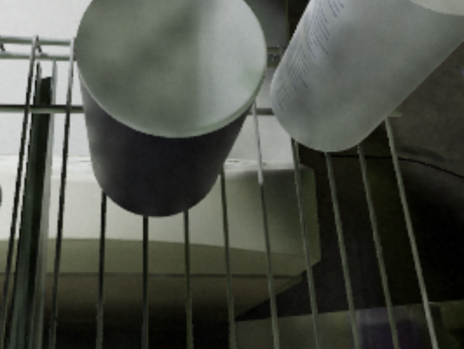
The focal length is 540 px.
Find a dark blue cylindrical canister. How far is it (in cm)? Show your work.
Position in the image: (142, 67)
Opposite edges: (82, 104), (265, 76)
Apparent span = sqrt((265 - 82)**2 + (104 - 76)**2) = 185 px
Actual span ~ 8.1 cm
Distance from the camera = focal length * actual span / apparent span = 540 * 8.1 / 185 = 23.6 cm
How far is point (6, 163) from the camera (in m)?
0.529
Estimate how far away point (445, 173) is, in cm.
180.5
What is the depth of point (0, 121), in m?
0.659
